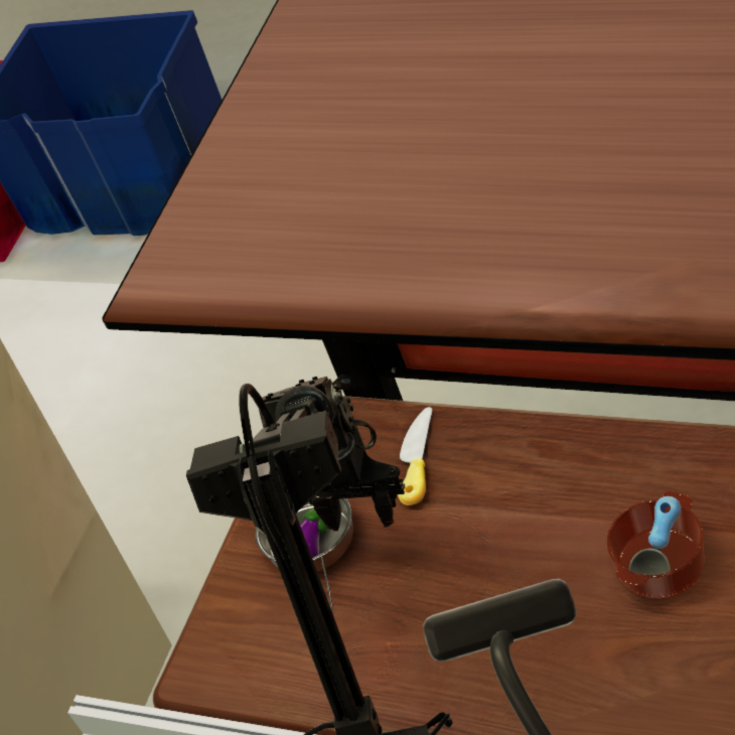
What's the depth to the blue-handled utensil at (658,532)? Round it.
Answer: around 1.5 metres
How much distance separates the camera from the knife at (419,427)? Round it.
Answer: around 1.7 metres
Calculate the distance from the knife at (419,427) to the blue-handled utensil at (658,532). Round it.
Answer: around 0.3 metres
